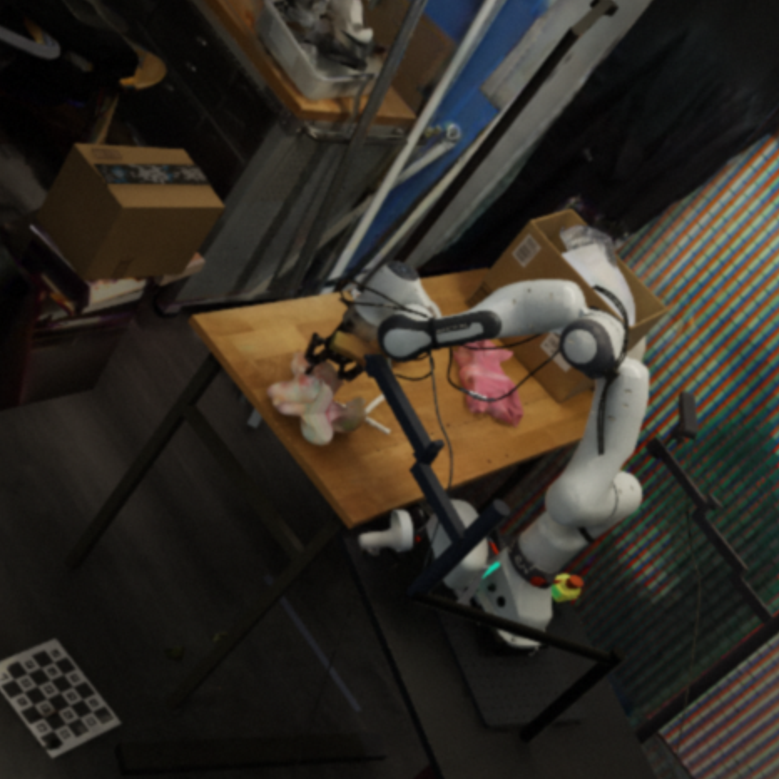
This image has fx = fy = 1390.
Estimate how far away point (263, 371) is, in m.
3.051
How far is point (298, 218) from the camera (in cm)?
426.6
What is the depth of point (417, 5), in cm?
370.5
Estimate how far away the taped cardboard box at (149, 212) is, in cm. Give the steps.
True span ≈ 45.4 cm
Endpoints: (36, 212), (223, 212)
Span in the image = 223 − 36 = 187 px
Distance = focal length × true span / span in the image = 1390 × 45.4 / 187 = 337.5 cm
